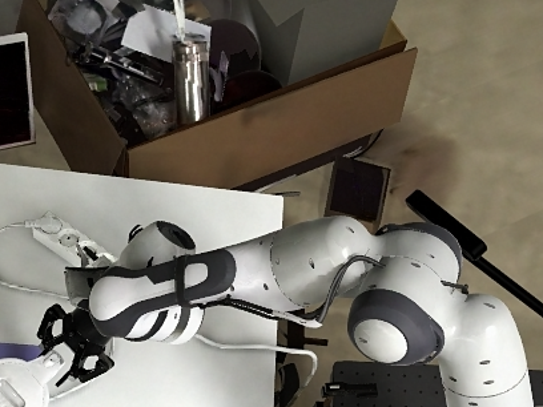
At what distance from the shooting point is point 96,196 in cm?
212.4

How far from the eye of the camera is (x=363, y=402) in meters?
1.938

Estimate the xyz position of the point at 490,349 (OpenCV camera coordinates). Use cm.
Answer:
(26.9, 17.9, 134.0)

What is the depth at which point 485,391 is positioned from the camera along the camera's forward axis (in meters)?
1.364

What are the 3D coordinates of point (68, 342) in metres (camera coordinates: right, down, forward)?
(-0.325, 0.223, 1.729)

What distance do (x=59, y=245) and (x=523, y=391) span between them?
0.960 metres

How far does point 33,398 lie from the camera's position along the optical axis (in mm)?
1712

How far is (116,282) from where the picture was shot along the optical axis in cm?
150.9

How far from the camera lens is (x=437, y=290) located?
134.6cm

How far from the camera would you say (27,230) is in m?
2.060

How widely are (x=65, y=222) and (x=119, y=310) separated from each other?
577 millimetres

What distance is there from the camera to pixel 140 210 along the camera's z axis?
212.0 cm

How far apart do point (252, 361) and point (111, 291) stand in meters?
0.539

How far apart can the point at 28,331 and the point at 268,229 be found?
0.506 metres

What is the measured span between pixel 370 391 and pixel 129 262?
0.557 metres

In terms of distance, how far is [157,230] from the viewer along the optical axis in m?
1.602

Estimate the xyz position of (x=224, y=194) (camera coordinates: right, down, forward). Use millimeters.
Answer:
(-94, -17, 2169)

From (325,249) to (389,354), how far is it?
154 millimetres
